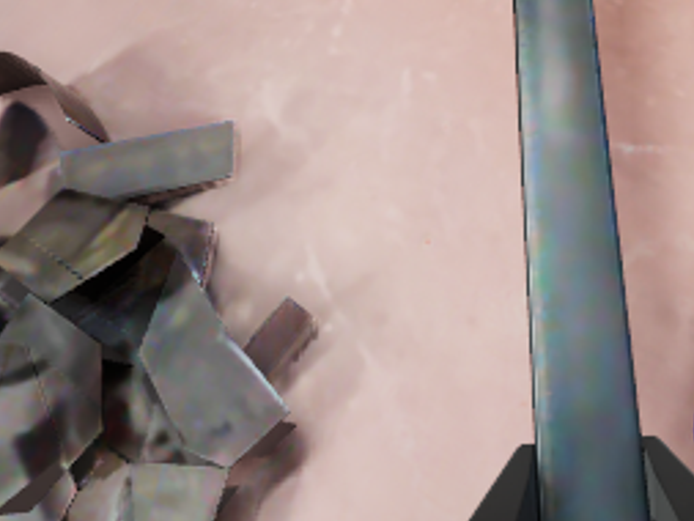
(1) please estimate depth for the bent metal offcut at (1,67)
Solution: About 279 mm
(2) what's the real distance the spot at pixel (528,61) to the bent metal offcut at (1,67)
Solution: About 218 mm
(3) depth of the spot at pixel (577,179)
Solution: About 116 mm
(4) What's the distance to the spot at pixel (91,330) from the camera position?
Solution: About 239 mm
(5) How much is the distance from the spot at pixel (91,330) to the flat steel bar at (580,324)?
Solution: About 180 mm
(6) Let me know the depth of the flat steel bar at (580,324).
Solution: About 106 mm
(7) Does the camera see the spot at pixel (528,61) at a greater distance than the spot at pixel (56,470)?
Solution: No
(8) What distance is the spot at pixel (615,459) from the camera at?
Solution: About 95 mm
